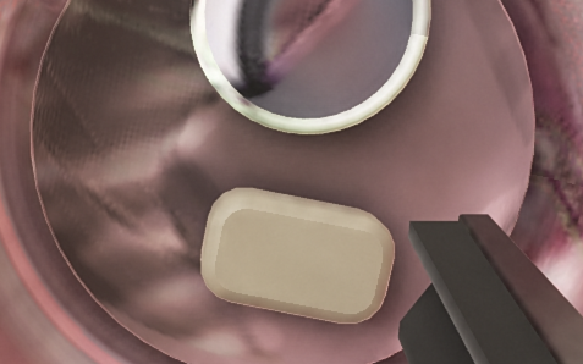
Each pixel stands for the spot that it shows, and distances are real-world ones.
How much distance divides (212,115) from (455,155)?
5.4cm

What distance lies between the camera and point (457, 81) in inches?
8.33

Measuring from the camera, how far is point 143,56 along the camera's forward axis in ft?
0.67

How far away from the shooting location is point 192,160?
209 millimetres

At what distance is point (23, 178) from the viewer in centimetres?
22.3

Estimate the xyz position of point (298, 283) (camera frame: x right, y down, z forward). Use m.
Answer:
(0.001, 0.021, 0.199)

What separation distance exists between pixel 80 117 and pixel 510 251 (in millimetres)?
107

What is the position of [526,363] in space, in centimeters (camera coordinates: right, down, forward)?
(2.6, 2.0, 10.8)

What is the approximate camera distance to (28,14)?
8.50 inches

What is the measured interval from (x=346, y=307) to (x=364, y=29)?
0.189ft

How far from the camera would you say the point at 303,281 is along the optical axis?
199 millimetres

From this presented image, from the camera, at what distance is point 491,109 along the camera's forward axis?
0.699 ft

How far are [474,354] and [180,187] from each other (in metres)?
0.11

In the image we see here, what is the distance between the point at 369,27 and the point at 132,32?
0.05 metres

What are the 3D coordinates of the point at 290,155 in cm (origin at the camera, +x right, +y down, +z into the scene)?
(0.0, -0.6, 21.0)

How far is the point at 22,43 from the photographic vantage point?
0.714ft

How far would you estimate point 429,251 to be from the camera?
0.13 m

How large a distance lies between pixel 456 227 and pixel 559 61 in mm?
96
